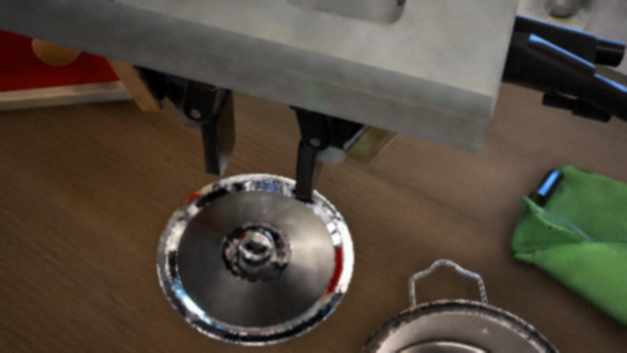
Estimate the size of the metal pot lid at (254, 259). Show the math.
True size: about 9.8 cm
Opposite edges: (156, 259), (353, 259)
Size in the image = 353 - 156 = 197 px
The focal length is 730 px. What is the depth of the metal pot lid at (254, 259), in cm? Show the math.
Distance = focal length * true size / size in the image = 730 * 9.8 / 197 = 36.3 cm
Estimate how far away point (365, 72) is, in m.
0.13
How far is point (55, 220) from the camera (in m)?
0.38
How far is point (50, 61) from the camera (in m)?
0.37
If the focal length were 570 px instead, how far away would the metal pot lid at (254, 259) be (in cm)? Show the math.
Distance = focal length * true size / size in the image = 570 * 9.8 / 197 = 28.4 cm
